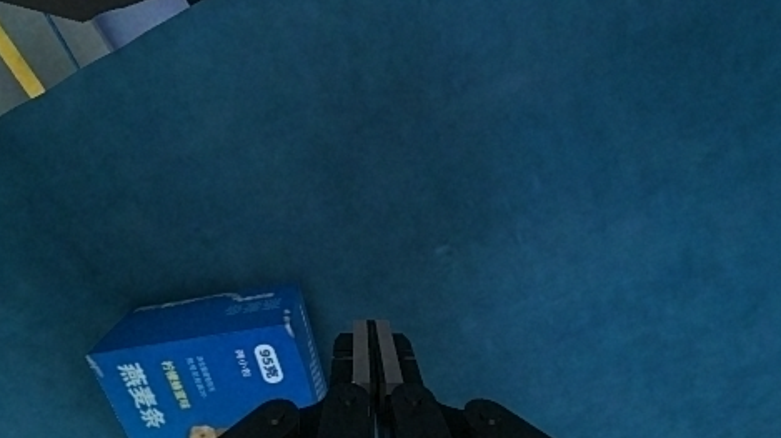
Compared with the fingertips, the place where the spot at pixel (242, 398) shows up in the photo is lower.
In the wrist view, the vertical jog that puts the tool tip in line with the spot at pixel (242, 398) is 4.9 cm down.
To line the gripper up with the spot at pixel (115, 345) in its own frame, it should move 12.1 cm left and 1.9 cm down.
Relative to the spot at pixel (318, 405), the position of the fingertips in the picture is higher.
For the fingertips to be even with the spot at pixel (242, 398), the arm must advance 3.3 cm.
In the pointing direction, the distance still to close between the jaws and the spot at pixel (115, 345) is 3.2 cm.
